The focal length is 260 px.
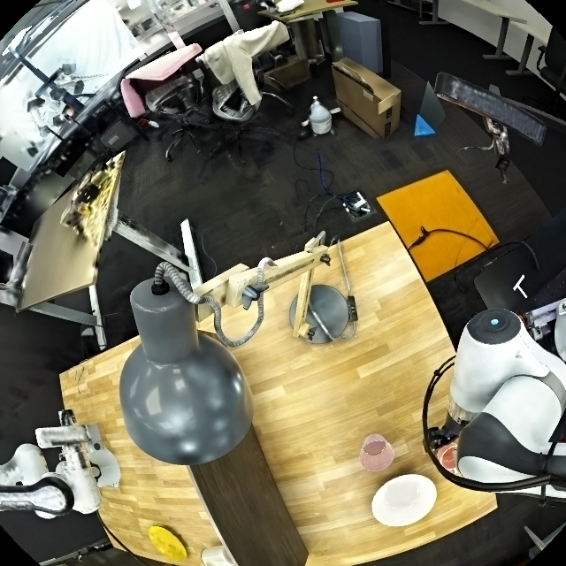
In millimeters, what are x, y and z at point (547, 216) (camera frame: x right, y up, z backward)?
(1864, 470, -1067)

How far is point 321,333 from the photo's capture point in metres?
0.607

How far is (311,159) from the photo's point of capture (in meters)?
1.666

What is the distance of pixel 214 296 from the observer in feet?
0.752

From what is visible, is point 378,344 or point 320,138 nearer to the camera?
point 378,344

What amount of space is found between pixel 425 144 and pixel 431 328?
5.223 feet

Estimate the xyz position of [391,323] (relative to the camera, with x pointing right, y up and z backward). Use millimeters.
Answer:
(261, -97, -576)

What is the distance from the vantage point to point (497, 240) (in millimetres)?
1162

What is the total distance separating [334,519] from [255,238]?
1483mm

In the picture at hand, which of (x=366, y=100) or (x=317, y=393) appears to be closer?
(x=317, y=393)

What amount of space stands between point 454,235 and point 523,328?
4.375 feet

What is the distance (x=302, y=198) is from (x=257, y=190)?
1.101 ft

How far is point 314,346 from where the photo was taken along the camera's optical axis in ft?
2.007

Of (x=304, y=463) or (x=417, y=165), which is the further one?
(x=417, y=165)

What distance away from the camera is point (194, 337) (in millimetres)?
203

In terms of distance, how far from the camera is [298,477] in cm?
52.1

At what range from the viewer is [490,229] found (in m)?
1.193

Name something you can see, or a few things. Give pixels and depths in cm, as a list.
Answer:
- white bowl (394, 502): 42.8 cm
- white jug (321, 124): 160.3 cm
- desk lamp (188, 409): 18.7 cm
- cardboard box (374, 89): 130.6 cm
- yellow plate (157, 536): 52.5 cm
